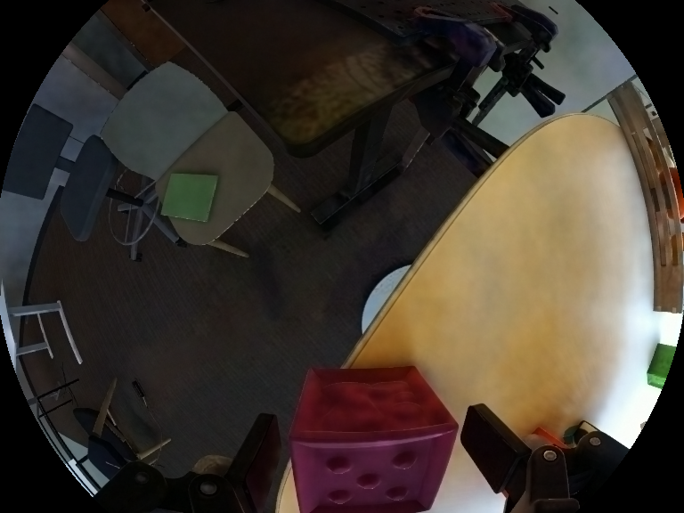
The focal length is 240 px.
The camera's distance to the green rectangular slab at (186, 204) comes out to 74.1 cm.
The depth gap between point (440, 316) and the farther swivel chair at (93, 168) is 45.5 cm.
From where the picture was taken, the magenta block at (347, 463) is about 5.9 cm away.
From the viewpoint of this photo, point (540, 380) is 11.0 cm away.
